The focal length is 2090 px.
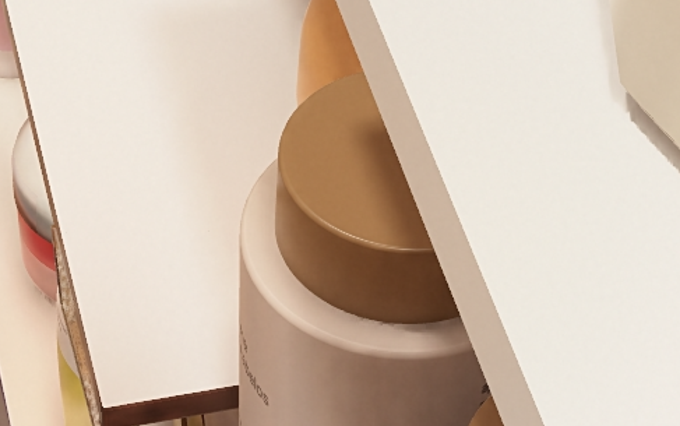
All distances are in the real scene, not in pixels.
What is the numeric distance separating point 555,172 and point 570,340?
2.0 centimetres

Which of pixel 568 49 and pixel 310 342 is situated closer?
pixel 568 49

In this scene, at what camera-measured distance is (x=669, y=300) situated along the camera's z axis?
0.177m

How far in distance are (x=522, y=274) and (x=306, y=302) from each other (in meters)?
0.183

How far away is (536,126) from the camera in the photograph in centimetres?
19.1

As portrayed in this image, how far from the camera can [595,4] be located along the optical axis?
0.666ft

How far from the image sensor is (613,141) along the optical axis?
19.0 centimetres

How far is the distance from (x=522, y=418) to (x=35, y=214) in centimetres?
72.1

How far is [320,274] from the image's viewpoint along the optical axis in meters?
0.355

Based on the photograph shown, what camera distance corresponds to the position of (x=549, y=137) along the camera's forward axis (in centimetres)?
19.0

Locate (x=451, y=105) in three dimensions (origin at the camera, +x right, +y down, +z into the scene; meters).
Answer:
(0.010, -0.010, 0.192)

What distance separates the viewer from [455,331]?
35.6 centimetres

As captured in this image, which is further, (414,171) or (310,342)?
(310,342)

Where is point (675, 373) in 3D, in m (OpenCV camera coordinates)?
(0.028, 0.013, 0.171)

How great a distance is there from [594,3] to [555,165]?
0.023 meters

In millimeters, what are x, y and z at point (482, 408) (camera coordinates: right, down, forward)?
(22, 30, 321)

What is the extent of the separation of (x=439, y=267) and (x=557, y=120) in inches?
6.14

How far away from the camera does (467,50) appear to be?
0.647 feet

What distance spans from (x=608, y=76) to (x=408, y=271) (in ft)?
0.501

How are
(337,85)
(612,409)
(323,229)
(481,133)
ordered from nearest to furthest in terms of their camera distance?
(612,409) → (481,133) → (323,229) → (337,85)

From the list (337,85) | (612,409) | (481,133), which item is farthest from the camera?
(337,85)

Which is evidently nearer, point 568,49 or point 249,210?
point 568,49

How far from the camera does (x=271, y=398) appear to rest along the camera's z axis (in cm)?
37.8
